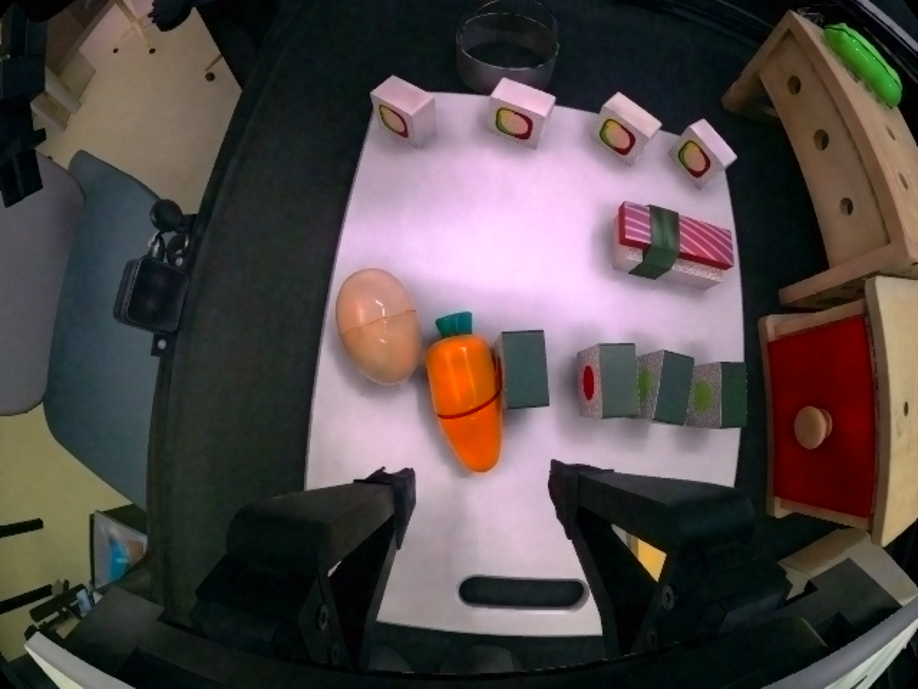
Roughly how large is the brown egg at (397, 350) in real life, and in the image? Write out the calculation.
Physical size ~ 3.6 cm
Opposite edges: (353, 363), (421, 343)
Apparent size = sqrt((421 - 353)**2 + (363 - 343)**2) = 71 px
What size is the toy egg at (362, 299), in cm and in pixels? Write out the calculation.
Physical size ~ 3.6 cm
Opposite edges: (335, 308), (405, 287)
Apparent size = sqrt((405 - 335)**2 + (308 - 287)**2) = 73 px
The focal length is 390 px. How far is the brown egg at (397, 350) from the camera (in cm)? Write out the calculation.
Depth = focal length * physical size / apparent size = 390 * 3.6 / 71 = 19.8 cm
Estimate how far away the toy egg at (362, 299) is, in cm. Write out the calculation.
Depth = focal length * physical size / apparent size = 390 * 3.6 / 73 = 19.2 cm
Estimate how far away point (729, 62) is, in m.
0.268
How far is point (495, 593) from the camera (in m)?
0.203
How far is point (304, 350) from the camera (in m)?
0.225
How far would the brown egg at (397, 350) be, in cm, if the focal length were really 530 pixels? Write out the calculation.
Depth = focal length * physical size / apparent size = 530 * 3.6 / 71 = 26.9 cm
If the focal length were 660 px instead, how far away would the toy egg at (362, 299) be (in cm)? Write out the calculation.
Depth = focal length * physical size / apparent size = 660 * 3.6 / 73 = 32.5 cm
